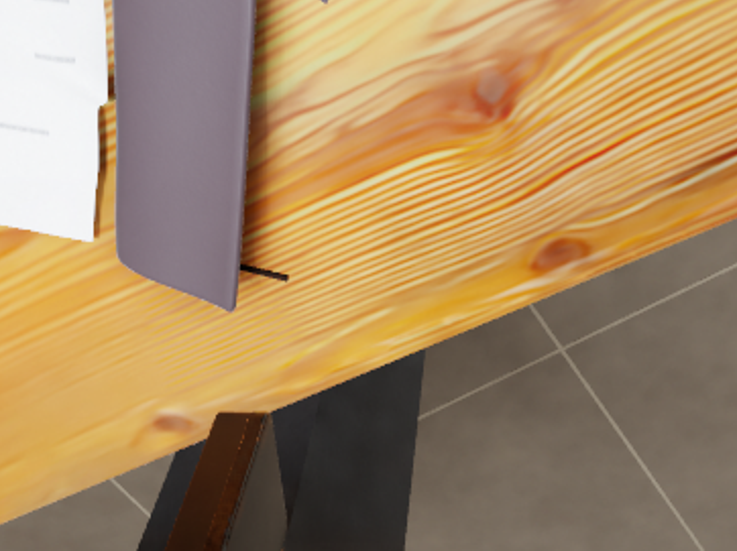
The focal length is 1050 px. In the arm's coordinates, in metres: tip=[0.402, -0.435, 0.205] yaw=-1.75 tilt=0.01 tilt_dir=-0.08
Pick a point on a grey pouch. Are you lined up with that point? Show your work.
Grey pouch: pixel (172, 234)
Going straight down, the gripper lands at: (515, 22)
Gap right in the picture ~ -0.106 m
Gap up in the picture ~ -0.061 m
Picture right, in the arm's axes = (cos(yaw), sin(yaw)) = (cos(-1.75), sin(-1.75)) = (-0.178, -0.984)
Picture up, in the arm's axes = (-sin(yaw), cos(yaw)) = (0.984, -0.178)
Move = gap right * picture right + gap up * picture up = -0.106 * (-0.178, -0.984) + (-0.061) * (0.984, -0.178) = (-0.041, 0.115) m
Target = tip + move = (0.402, -0.435) + (-0.041, 0.115) = (0.361, -0.320) m
Distance to move = sqrt((-0.041)**2 + 0.115**2) = 0.122 m
Lined up (within 0.02 m)? 0.122 >= 0.02, so no
